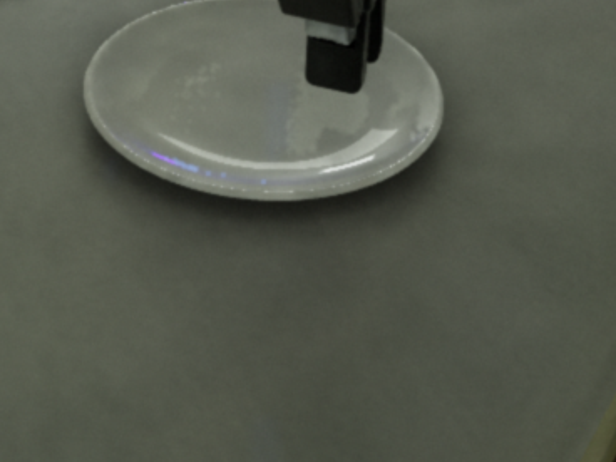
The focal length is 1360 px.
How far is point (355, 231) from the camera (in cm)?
48.2
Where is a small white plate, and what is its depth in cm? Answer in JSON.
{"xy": [184, 67], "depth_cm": 54.7}
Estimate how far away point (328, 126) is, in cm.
52.4
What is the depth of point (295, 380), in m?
0.422
